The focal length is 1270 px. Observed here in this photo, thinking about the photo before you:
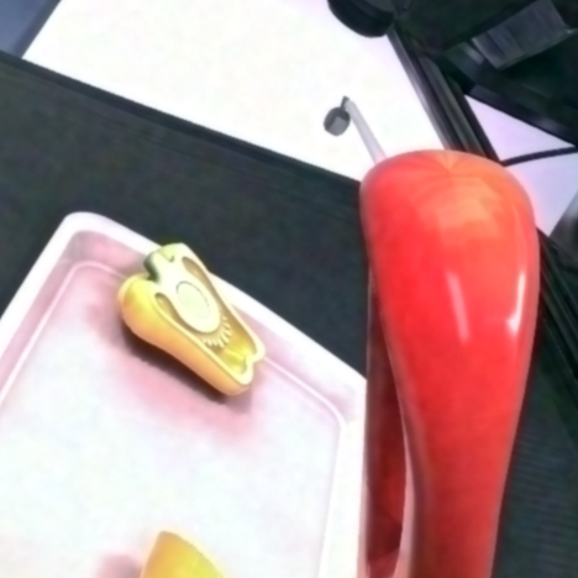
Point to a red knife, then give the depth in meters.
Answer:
(448, 488), 0.054 meters

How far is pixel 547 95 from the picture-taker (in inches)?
35.12

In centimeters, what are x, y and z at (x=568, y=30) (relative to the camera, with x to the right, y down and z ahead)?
(8.1, -7.5, 37.4)

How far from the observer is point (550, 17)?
0.374 meters

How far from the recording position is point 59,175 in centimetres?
52.9

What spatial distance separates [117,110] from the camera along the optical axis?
1.950 feet

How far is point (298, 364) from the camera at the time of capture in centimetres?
51.3

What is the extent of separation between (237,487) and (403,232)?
0.394 metres

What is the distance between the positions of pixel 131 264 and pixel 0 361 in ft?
0.328

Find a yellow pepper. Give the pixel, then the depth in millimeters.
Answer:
(187, 299), 465 millimeters

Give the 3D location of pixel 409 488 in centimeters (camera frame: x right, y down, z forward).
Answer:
(0.6, 0.9, 5.8)

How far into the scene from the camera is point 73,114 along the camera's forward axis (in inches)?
22.47

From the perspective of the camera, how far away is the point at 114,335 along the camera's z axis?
467 mm

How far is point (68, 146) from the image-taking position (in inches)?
21.62
